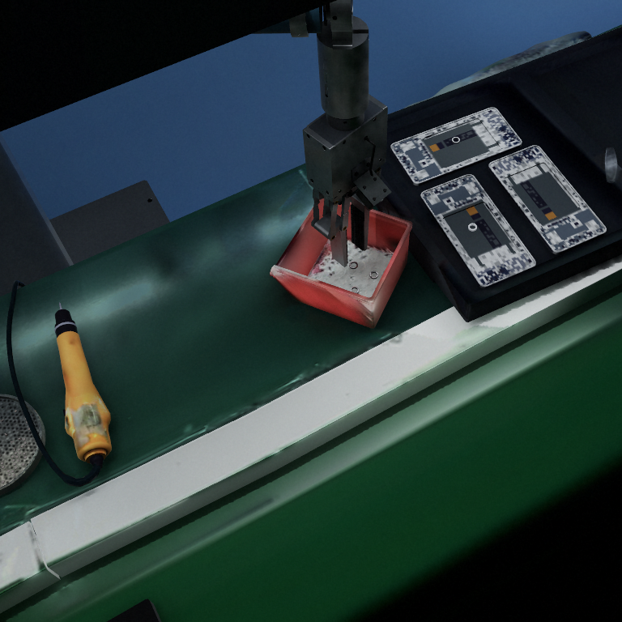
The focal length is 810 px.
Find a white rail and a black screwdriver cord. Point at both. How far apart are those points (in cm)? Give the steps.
White rail: at (228, 470), depth: about 89.9 cm
Black screwdriver cord: at (67, 480), depth: about 86.8 cm
Difference across the image: about 16.8 cm
Depth difference = 89.9 - 86.8 = 3.1 cm
Straight-line distance = sqrt(difference across the image^2 + depth difference^2) = sqrt(16.8^2 + 3.1^2) = 17.1 cm
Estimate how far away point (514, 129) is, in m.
1.124
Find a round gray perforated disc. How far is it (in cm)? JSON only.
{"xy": [5, 480], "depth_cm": 89.8}
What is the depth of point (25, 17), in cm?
40.6
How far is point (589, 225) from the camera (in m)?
1.027
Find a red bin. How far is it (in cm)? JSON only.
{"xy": [291, 279], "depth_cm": 97.3}
